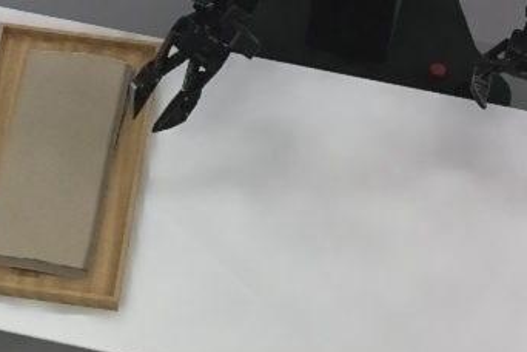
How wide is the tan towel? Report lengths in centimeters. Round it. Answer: around 17 cm
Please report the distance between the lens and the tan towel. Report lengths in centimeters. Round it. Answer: around 448 cm
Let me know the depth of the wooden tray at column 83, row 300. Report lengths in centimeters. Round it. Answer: around 434 cm
